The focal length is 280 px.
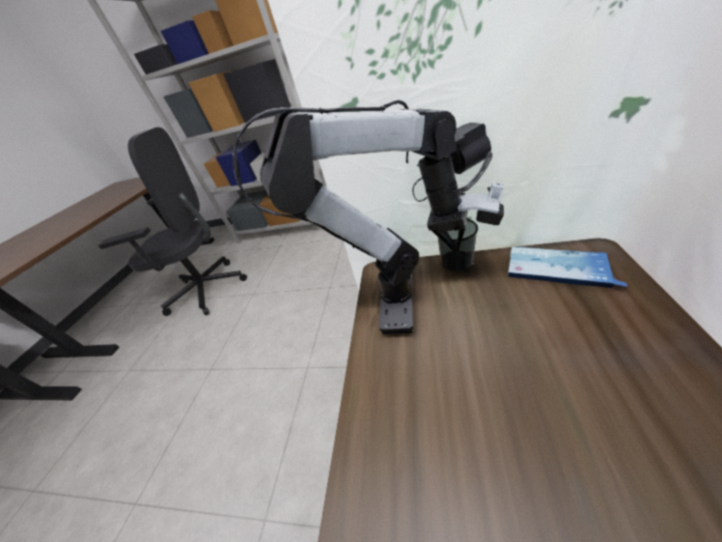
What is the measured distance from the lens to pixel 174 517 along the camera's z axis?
107.1 centimetres

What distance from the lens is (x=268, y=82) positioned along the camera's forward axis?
1876mm

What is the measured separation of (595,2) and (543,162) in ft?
0.776

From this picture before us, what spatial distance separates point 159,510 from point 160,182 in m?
1.558

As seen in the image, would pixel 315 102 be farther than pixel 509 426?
Yes

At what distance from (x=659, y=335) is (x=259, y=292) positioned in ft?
6.580

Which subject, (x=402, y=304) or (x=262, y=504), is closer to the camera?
(x=402, y=304)

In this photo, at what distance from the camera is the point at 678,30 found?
40.4cm

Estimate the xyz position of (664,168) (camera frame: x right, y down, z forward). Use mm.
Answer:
(531, -179, 485)

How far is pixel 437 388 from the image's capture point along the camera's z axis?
0.478 metres

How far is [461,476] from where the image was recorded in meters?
0.381

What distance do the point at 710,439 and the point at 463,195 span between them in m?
0.475

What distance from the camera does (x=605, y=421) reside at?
1.283 ft

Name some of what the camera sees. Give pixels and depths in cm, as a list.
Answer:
- black mesh pen cup [455,264]: 63.7 cm

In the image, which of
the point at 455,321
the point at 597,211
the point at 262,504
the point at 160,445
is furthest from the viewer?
the point at 160,445

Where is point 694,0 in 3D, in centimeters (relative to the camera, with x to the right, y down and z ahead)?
(45.8, -37.1, 38.0)

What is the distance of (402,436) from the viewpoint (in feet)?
1.426

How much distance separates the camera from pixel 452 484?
1.236ft
